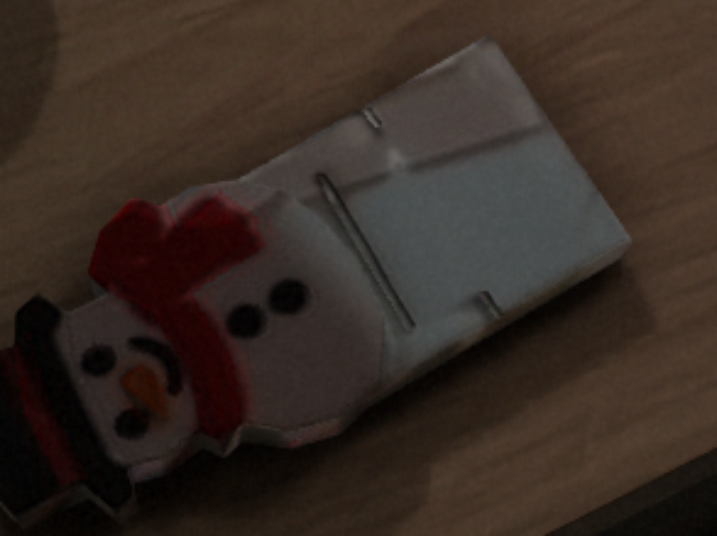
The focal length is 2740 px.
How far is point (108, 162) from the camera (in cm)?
33.9
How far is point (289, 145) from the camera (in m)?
0.339
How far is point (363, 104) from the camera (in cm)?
34.1
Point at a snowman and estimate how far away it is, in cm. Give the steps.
Pixel: (312, 258)
Edge pixels: (222, 181), (337, 433)
Apparent size = sqrt((337 - 222)**2 + (433 - 181)**2) = 277 px
Real size ~ 3.3 cm
Depth = focal length * real size / apparent size = 2740 * 3.3 / 277 = 32.6 cm
